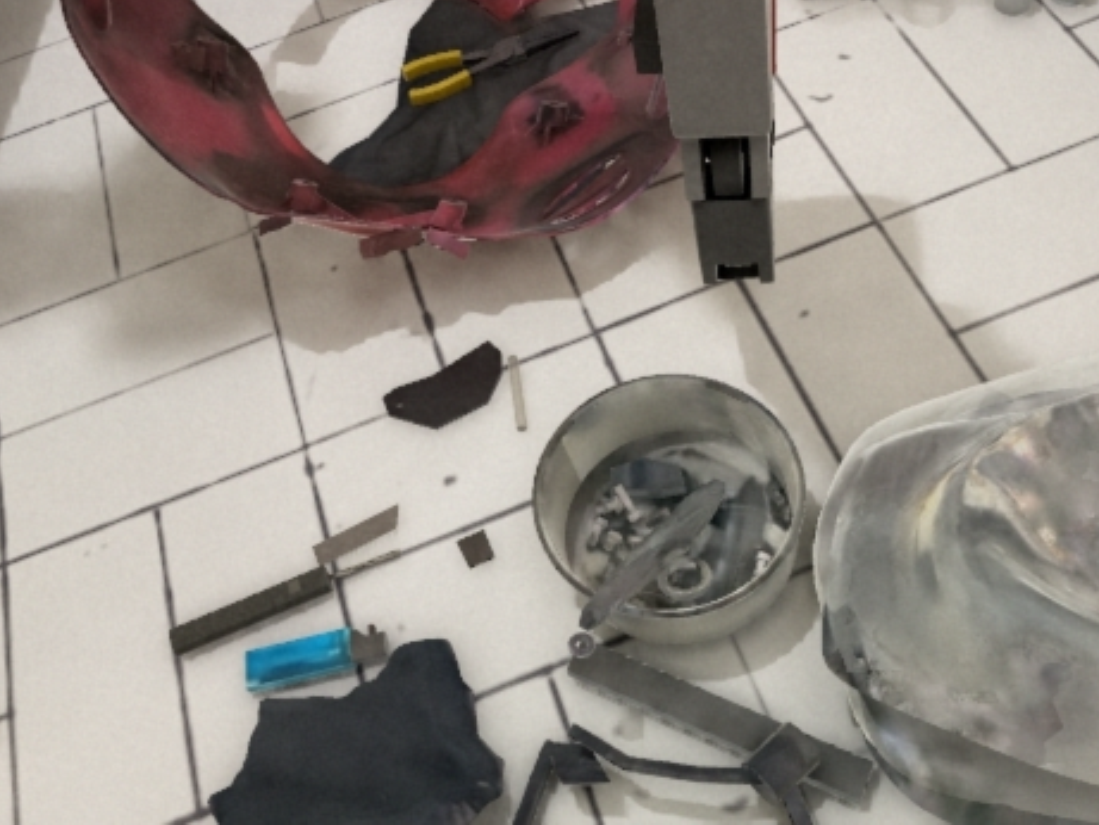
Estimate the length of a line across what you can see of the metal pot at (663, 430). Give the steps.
Real size ≈ 14.5 cm
Edges: (532, 509), (805, 509)
Size in pixels = 805 − 532 = 273 px
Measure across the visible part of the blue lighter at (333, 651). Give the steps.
Real size ≈ 8.2 cm
Edges: (245, 672), (388, 639)
Size in pixels = √((388 − 245)² + (672 − 639)²) = 147 px
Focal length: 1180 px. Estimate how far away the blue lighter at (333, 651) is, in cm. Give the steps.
Distance from the camera = focal length × real size / size in pixels = 1180 × 8.2 / 147 = 65.8 cm
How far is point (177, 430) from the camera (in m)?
0.774
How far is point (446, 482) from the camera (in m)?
0.721
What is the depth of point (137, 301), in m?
0.843
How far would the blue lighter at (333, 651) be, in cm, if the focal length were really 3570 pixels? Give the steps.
Distance from the camera = focal length × real size / size in pixels = 3570 × 8.2 / 147 = 199.1 cm
